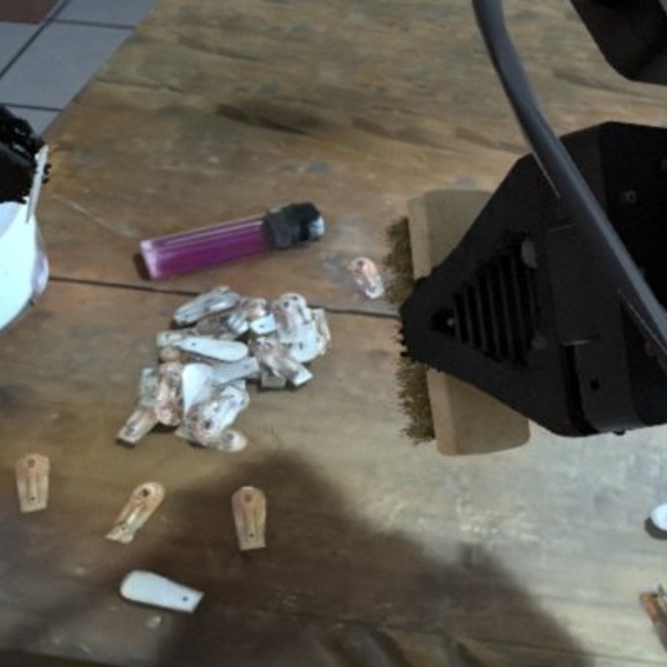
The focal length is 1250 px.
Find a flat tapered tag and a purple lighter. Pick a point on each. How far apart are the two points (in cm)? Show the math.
Flat tapered tag: pixel (139, 581), depth ~ 41.9 cm
Purple lighter: pixel (290, 229), depth ~ 55.2 cm
Offset in the image plane ~ 13.3 cm
Depth offset = 55.2 - 41.9 = 13.3 cm
Straight-line distance = sqrt(offset in the image plane**2 + depth offset**2) = sqrt(13.3**2 + 13.3**2) = 18.8 cm
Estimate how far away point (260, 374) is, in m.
0.49
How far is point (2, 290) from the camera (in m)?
0.50
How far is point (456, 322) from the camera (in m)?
0.33
